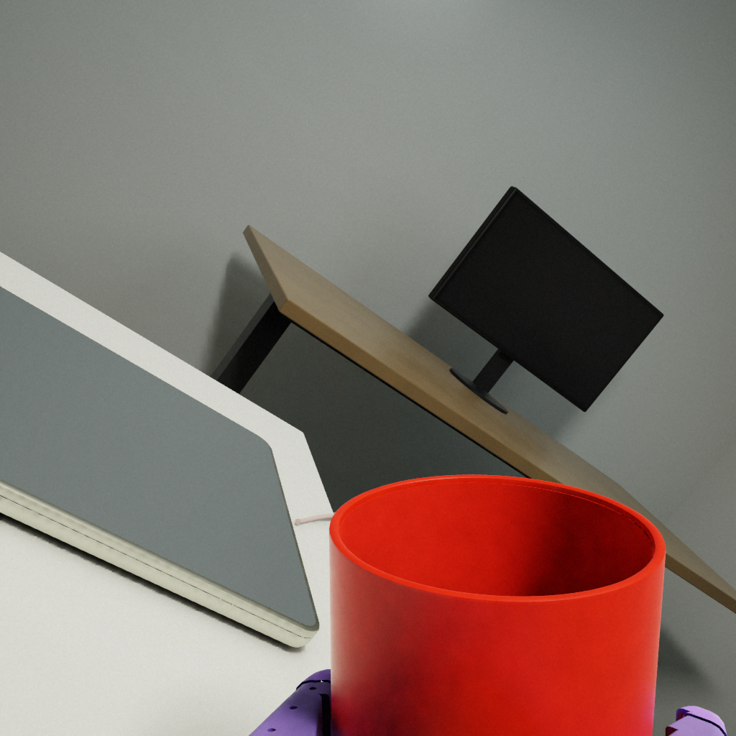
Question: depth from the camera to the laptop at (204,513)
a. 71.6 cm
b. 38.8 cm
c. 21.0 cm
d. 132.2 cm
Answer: b

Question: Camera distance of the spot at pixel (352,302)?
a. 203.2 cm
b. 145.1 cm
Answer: a

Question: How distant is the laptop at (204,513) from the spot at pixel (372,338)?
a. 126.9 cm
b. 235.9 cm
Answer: a

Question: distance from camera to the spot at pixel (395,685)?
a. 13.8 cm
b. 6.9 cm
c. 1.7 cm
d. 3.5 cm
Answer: a

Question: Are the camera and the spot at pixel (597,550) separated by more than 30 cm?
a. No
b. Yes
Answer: a

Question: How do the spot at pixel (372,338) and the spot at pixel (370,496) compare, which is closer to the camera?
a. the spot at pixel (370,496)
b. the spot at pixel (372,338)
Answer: a

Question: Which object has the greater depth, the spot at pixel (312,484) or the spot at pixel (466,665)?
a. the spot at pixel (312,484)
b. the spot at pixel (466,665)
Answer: a

